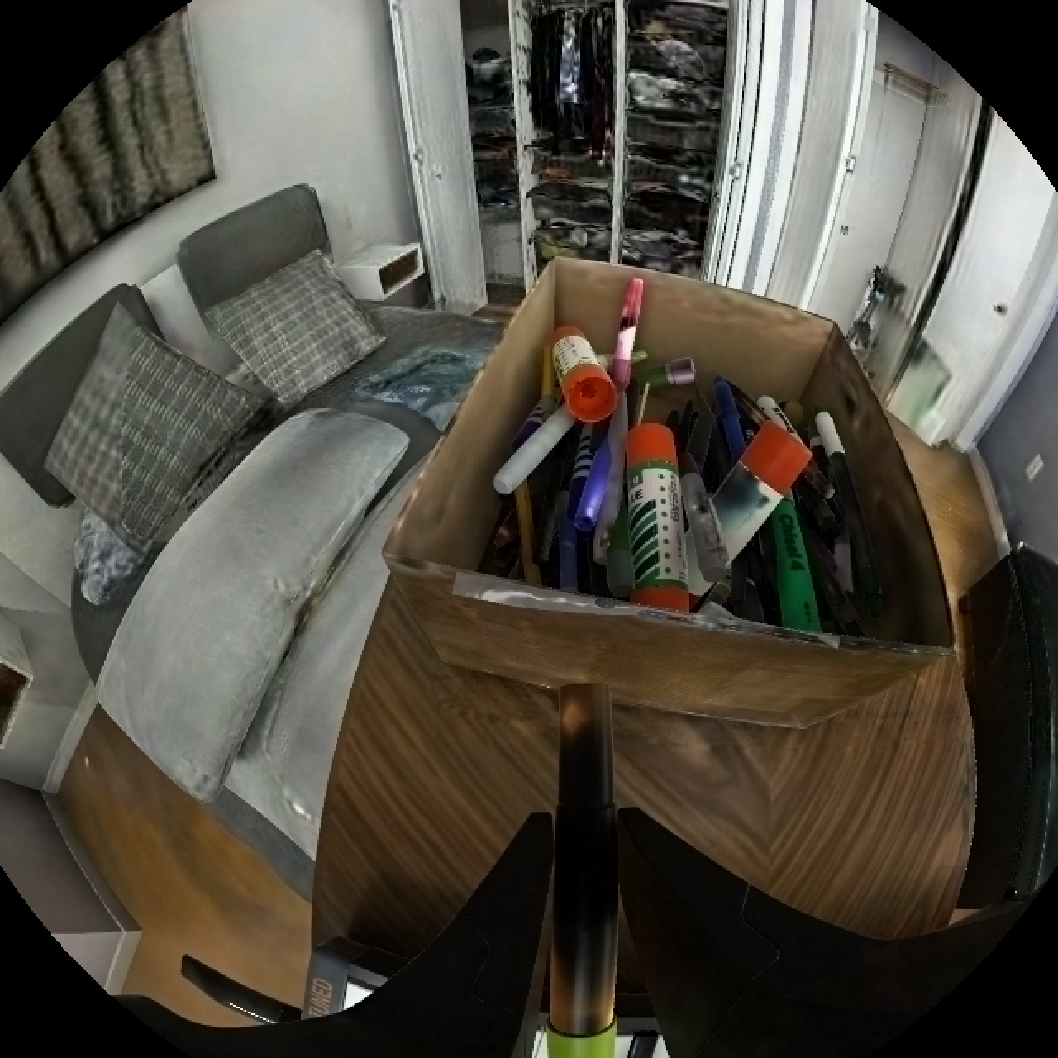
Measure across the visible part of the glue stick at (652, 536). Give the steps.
Physical span: about 2.4 cm
Edges: (630, 537), (684, 536)
Span in pixels = sqrt((684 - 630)^2 + (537 - 536)^2) = 54 px
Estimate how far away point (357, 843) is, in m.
0.155
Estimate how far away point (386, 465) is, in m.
0.684
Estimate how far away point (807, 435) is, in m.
0.220
